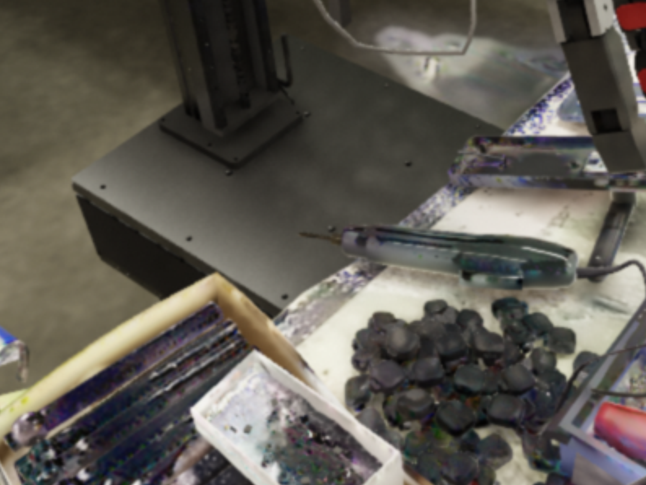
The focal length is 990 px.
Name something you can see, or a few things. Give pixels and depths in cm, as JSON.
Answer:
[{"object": "dark green electric screwdriver", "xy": [532, 261], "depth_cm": 90.4}, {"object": "white box", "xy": [298, 445], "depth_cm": 73.7}]

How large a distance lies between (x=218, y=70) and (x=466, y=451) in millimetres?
954

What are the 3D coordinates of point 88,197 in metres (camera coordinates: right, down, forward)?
(-0.374, -0.071, 1.630)

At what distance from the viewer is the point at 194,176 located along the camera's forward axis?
5.295 ft

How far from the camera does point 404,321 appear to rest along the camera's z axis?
2.995 feet

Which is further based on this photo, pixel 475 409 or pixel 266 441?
pixel 475 409

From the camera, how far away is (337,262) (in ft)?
4.750

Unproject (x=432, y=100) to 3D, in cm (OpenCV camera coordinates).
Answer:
(18.8, -24.6, 170.3)

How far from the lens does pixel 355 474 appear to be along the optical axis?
0.710 metres

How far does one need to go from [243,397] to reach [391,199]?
0.804 meters

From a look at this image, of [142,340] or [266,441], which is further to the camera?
[142,340]

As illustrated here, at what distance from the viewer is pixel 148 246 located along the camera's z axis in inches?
61.99

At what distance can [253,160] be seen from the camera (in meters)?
1.630

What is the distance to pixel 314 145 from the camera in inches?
64.68

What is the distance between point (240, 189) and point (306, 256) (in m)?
0.190

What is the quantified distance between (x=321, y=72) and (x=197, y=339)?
3.375 feet

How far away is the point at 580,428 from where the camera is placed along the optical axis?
0.762 meters

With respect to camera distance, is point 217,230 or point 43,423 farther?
point 217,230
